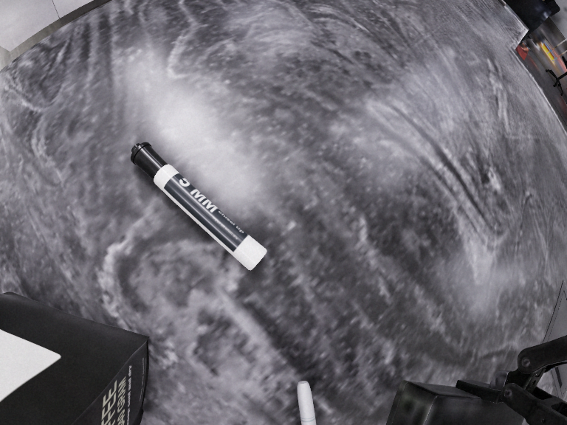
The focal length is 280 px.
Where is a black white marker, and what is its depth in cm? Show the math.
Position in the image: (203, 209)
Edge pixels: (158, 170), (259, 261)
Apparent size = sqrt((259 - 158)**2 + (261 - 170)**2) = 136 px
Actual size ~ 9.1 cm
Depth = focal length * actual size / apparent size = 280 * 9.1 / 136 = 18.7 cm
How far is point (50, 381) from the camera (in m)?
0.064
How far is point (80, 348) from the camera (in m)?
0.100
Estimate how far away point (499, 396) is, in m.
0.100
